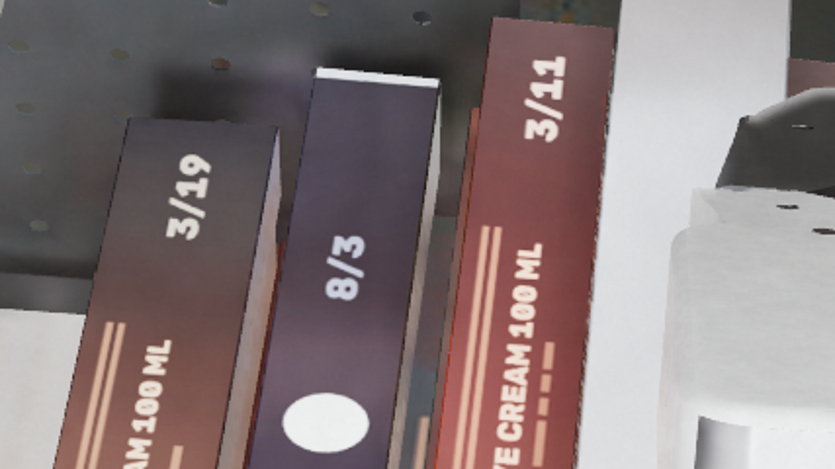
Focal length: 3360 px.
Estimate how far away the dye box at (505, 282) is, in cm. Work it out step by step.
Physical span ≈ 3.5 cm
Edges: (457, 278), (590, 291)
Span in pixels = √((590 − 457)² + (291 − 278)²) = 134 px
Depth = focal length × physical span ÷ span in pixels = 3360 × 3.5 ÷ 134 = 87.8 cm
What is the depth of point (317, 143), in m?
0.958
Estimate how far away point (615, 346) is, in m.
0.834
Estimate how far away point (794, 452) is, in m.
0.519
